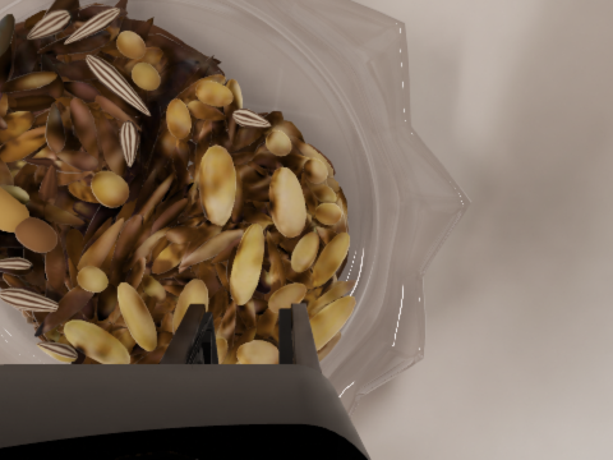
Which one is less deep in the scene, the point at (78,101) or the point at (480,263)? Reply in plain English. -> Comparing how far the point at (78,101) and the point at (480,263) are from the camera, the nearer is the point at (78,101).
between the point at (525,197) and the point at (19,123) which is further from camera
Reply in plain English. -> Measured from the camera, the farther of the point at (525,197) and the point at (19,123) is the point at (525,197).
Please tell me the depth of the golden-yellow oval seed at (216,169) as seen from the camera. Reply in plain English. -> The distance between the lens and the golden-yellow oval seed at (216,169) is 14.1 cm.
